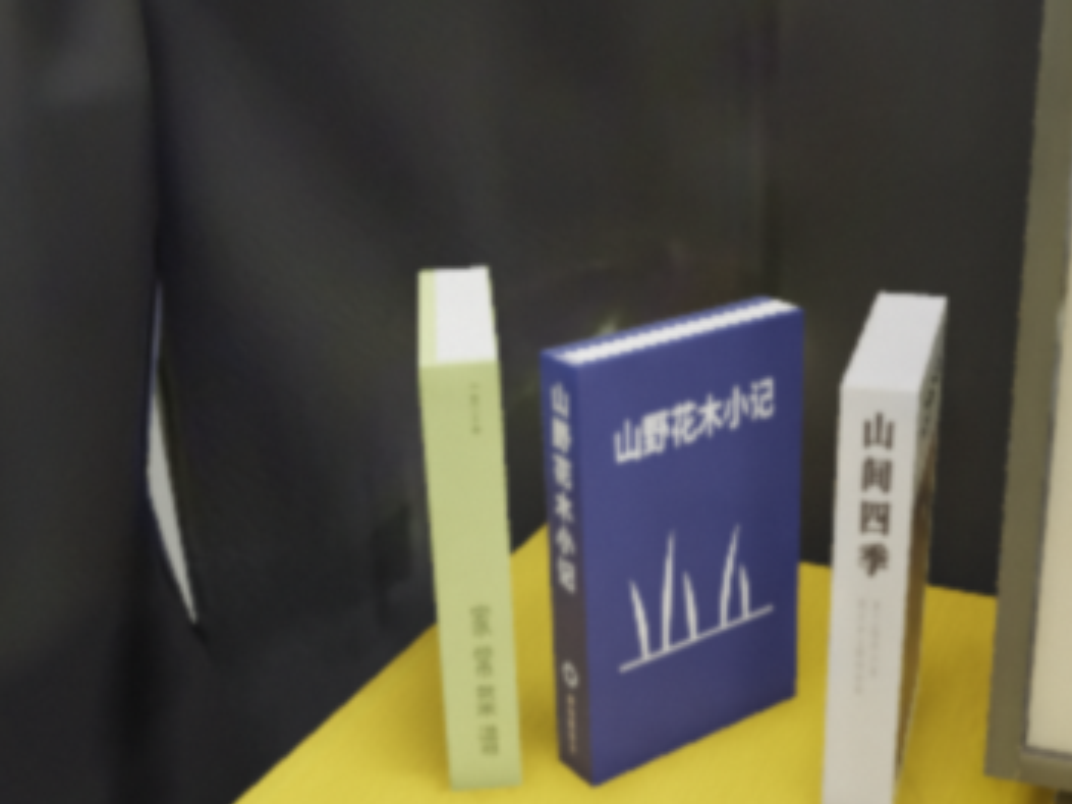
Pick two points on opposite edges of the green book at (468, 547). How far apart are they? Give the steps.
Real span ≈ 29.7 cm
Endpoints: (453, 269), (482, 787)
Span in the image = sqrt((482 - 453)^2 + (787 - 269)^2) = 519 px
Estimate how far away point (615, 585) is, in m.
0.90
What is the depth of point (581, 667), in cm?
90.8
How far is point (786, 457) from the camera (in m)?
0.94
